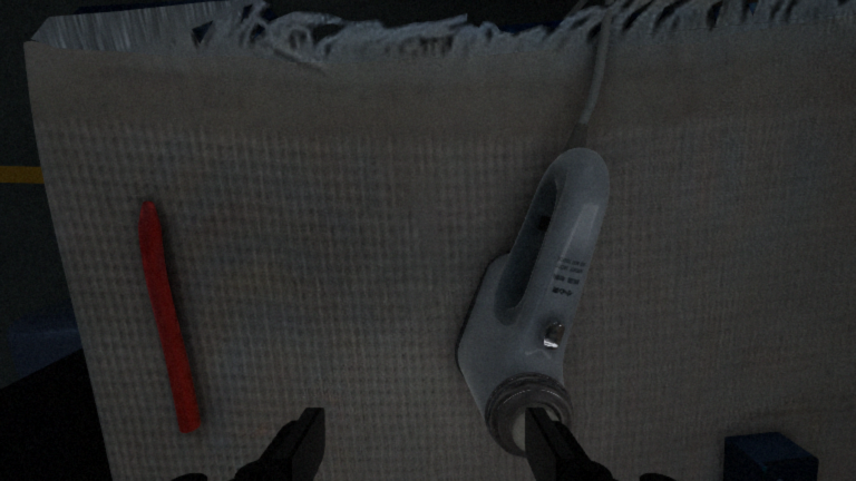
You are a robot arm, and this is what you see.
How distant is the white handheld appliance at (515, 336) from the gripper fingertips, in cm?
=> 10.1
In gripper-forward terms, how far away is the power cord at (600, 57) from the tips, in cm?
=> 11.2
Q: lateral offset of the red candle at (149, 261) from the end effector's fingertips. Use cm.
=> 21.8 left
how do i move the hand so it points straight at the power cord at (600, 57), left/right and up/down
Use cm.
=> 12.6 right; 20.9 up
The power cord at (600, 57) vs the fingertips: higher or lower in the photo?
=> higher
